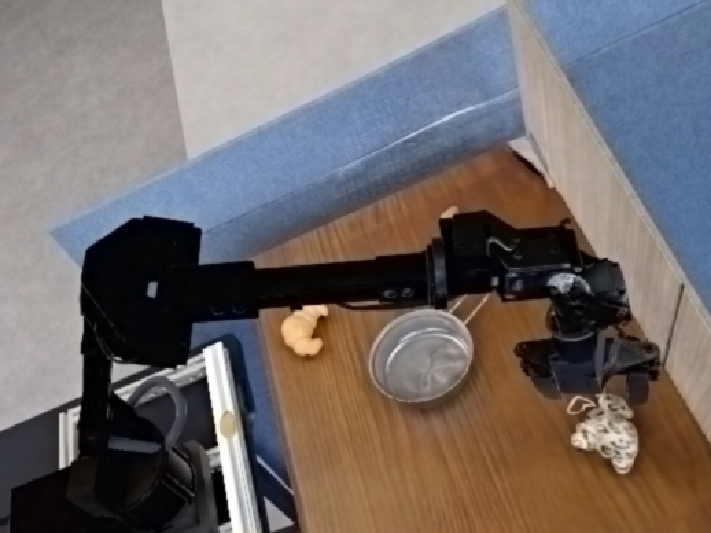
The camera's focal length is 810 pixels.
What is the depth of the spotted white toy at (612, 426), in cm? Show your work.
Actual size ≈ 4.8 cm
Edge pixels: (599, 454), (625, 402)
Apparent size = √((625 − 599)² + (454 − 402)²) = 58 px
Distance from the camera = focal length × actual size ÷ apparent size = 810 × 4.8 ÷ 58 = 67.0 cm
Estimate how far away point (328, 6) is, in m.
1.140
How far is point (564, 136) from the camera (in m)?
0.693
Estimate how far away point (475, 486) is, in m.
0.696
